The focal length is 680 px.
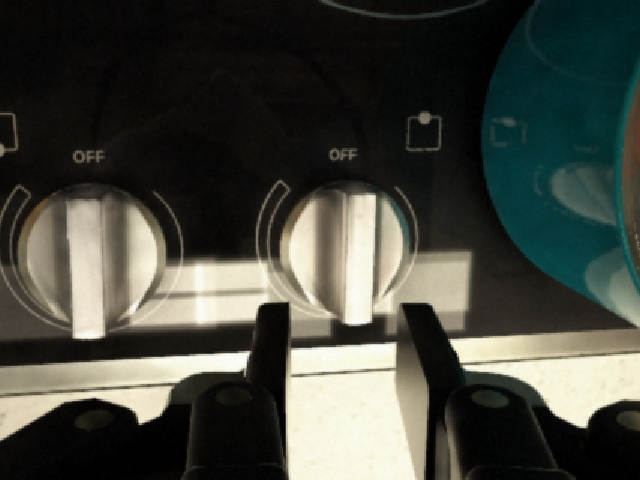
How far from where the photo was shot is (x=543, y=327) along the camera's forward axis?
23.8cm

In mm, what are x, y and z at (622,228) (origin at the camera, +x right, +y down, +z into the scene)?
(62, -2, 142)

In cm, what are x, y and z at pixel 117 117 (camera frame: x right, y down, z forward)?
(-5.8, -3.5, 19.4)

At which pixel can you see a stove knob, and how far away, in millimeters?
[363,239], 195 millimeters

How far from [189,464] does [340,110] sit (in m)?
0.14

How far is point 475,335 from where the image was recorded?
0.764ft

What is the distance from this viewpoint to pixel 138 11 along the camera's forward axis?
0.19 m

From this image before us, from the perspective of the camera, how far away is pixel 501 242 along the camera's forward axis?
0.746 ft

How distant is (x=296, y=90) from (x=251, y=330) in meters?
0.08

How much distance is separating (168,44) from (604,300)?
13.6 centimetres

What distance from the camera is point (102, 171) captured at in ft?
0.64

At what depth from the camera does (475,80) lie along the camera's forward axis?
21.3 cm

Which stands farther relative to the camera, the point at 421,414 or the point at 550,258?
the point at 550,258

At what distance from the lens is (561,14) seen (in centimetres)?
17.5

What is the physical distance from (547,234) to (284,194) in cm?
7.7

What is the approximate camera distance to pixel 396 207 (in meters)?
0.21

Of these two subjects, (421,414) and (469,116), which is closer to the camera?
(421,414)

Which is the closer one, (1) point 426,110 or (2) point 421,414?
(2) point 421,414
